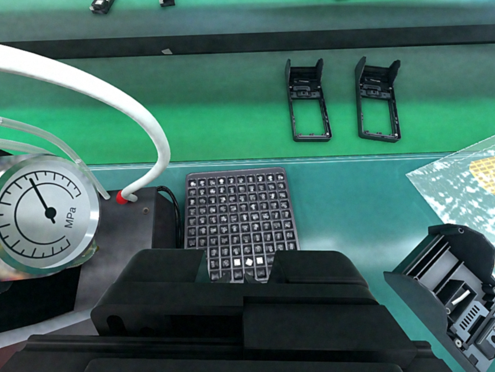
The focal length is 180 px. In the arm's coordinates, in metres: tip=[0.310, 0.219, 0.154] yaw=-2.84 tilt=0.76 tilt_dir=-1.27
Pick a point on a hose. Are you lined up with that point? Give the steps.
Hose: at (40, 133)
Where the gripper would land if it went straight down: (236, 268)
Gap right in the picture ≈ -0.130 m
Gap up in the picture ≈ 0.093 m
Picture right, in the arm's axes = (cos(yaw), sin(yaw)) = (cos(-2.84), sin(-2.84)) = (-0.955, -0.297)
Picture up, in the arm's axes = (-sin(yaw), cos(yaw)) = (0.297, -0.955)
Move = gap right * picture right + gap up * picture up = -0.130 * (-0.955, -0.297) + 0.093 * (0.297, -0.955) = (0.152, -0.050) m
Goal = tip + move = (0.310, 0.219) + (0.152, -0.050) = (0.462, 0.169) m
Distance to move = sqrt(0.152^2 + (-0.050)^2) = 0.160 m
Lined up (within 0.02 m)? 0.160 >= 0.02, so no
